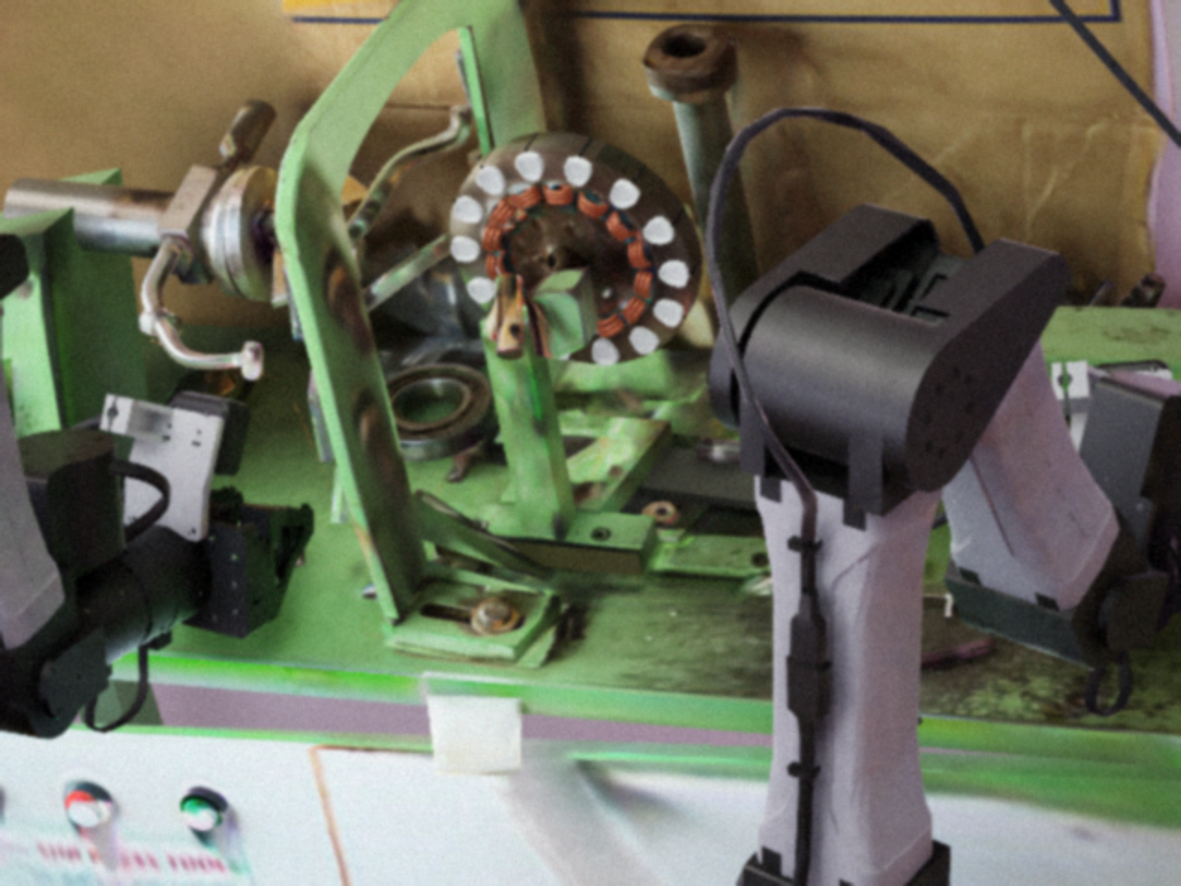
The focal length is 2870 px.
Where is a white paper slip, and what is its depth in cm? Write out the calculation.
Position in the image: (473, 752)
Edges: (431, 735), (519, 735)
Size in the image = 519 - 431 = 88 px
Physical size ≈ 5.0 cm
Depth = focal length × physical size / size in the image = 2870 × 5.0 / 88 = 163.1 cm
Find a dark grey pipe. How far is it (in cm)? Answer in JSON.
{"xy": [711, 52], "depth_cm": 159.7}
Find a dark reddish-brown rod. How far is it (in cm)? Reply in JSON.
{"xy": [949, 652], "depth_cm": 153.2}
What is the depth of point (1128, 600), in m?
1.30
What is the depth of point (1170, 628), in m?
1.53
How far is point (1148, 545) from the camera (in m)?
1.35
